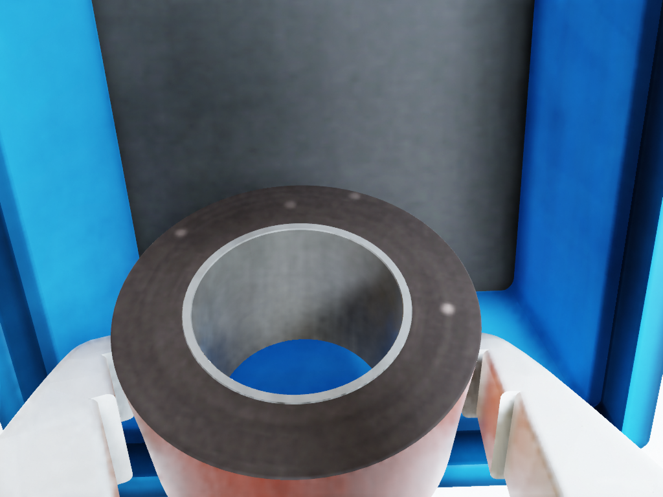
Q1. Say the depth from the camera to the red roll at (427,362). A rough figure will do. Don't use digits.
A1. Eight centimetres

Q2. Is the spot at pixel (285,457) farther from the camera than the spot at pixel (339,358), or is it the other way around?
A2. The spot at pixel (339,358)

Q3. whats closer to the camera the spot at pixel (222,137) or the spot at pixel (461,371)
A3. The spot at pixel (461,371)

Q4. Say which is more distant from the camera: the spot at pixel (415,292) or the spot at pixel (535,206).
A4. The spot at pixel (535,206)

